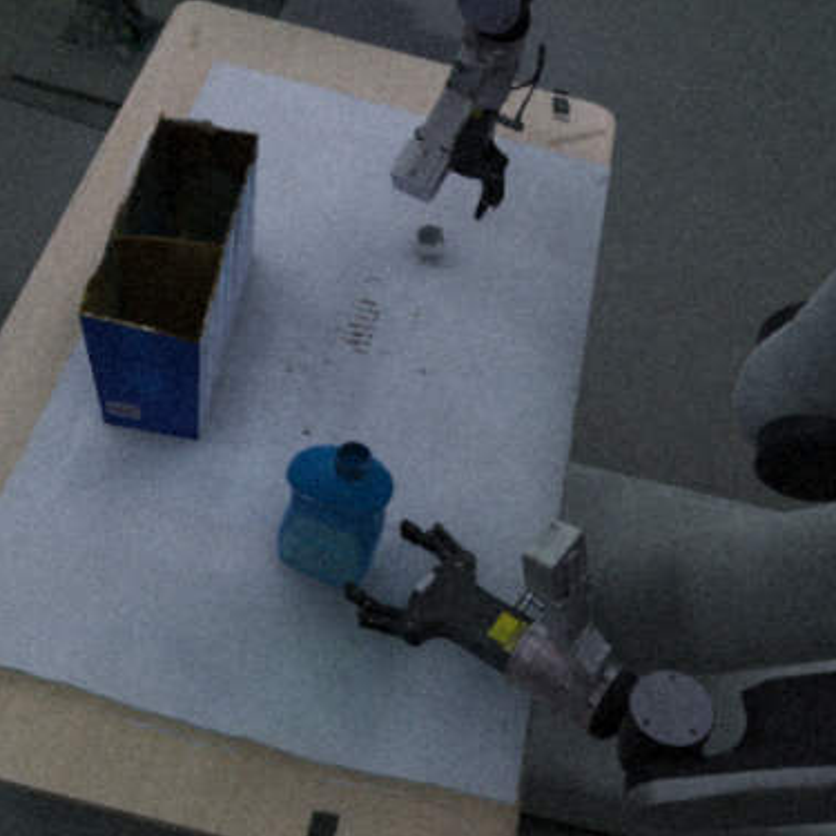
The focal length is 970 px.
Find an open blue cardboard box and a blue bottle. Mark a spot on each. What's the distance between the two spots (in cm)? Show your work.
Open blue cardboard box: pixel (161, 244), depth ≈ 84.1 cm
Blue bottle: pixel (333, 549), depth ≈ 80.9 cm
Gap across the image ≈ 30.1 cm
Depth gap = 84.1 - 80.9 = 3.2 cm
Straight-line distance = sqrt(gap across the image^2 + depth gap^2) = sqrt(30.1^2 + 3.2^2) = 30.3 cm
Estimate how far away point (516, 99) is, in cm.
125.0
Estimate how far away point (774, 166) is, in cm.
223.5
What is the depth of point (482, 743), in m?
0.82
